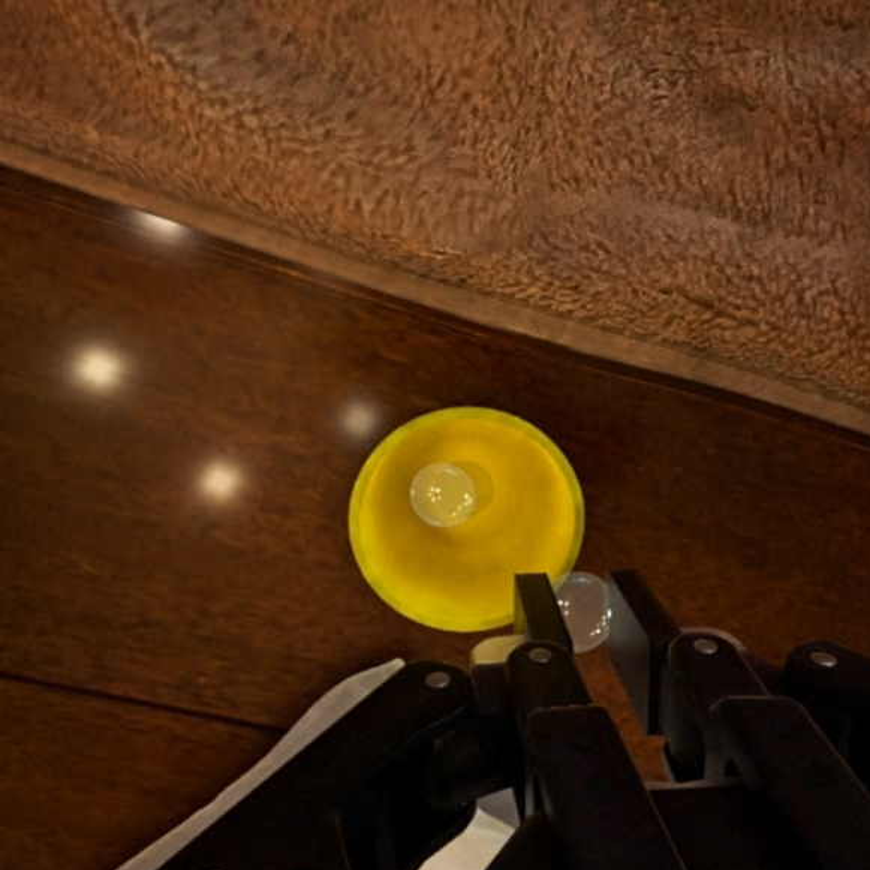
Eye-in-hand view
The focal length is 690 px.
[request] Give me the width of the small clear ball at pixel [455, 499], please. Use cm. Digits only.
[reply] 1.9
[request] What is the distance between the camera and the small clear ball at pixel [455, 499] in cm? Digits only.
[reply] 19.9
